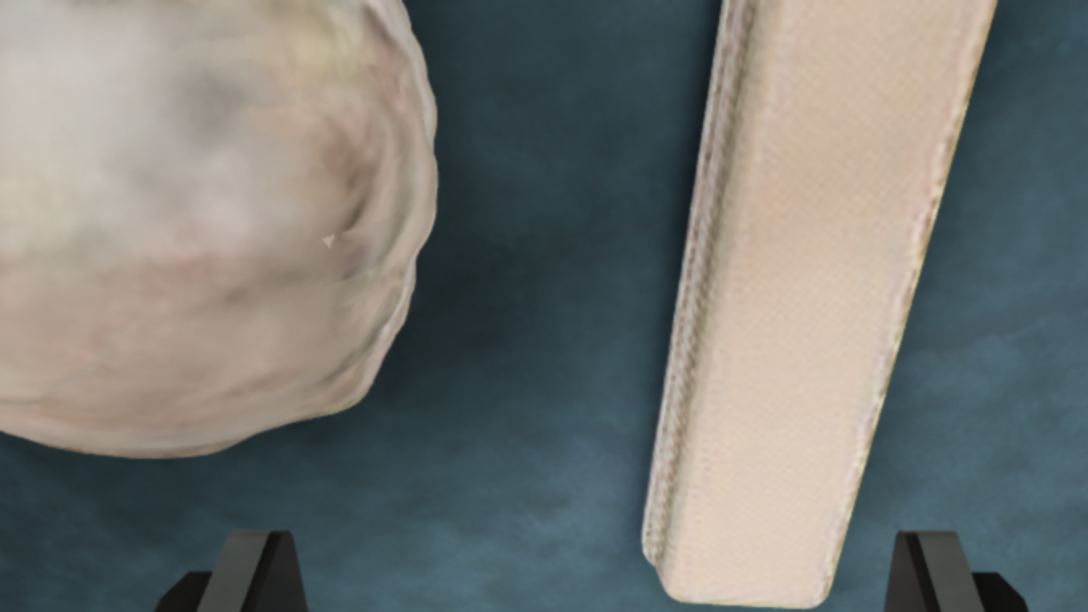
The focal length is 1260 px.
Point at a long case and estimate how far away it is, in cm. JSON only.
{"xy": [845, 232], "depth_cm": 25.5}
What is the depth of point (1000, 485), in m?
0.33
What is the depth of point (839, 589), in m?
0.35
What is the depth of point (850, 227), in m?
0.25
